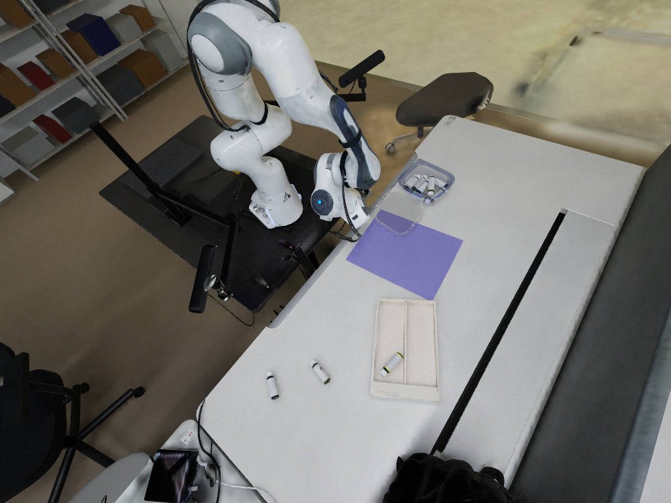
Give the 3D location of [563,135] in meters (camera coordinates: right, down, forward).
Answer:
(1.619, -0.820, 2.219)

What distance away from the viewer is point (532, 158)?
4.057ft

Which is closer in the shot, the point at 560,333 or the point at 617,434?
the point at 617,434

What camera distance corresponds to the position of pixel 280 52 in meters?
0.594

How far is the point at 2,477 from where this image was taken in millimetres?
1166

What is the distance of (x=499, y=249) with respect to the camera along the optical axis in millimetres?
1054

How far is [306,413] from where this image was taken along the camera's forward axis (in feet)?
2.910

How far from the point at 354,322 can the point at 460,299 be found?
13.41 inches

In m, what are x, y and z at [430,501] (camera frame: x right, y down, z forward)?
(0.142, 0.372, 0.465)

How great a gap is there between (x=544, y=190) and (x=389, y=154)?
1.418 metres

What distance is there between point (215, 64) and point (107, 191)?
1.309m

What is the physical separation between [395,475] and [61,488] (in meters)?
1.691

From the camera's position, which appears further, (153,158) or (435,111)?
(435,111)

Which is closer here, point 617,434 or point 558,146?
point 617,434

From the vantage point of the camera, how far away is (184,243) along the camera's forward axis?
1272 millimetres

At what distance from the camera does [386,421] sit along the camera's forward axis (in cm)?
84.3

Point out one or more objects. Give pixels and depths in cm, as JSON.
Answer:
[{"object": "light wooden tray", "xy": [417, 341], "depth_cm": 93.9}, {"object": "black box", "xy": [173, 471], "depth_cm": 83.2}, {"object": "black seat", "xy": [469, 90], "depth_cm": 199.9}, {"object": "closed laptop", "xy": [183, 152], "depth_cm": 158.3}, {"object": "purple mat", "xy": [413, 266], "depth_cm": 107.4}]

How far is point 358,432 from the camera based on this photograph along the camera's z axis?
33.11 inches
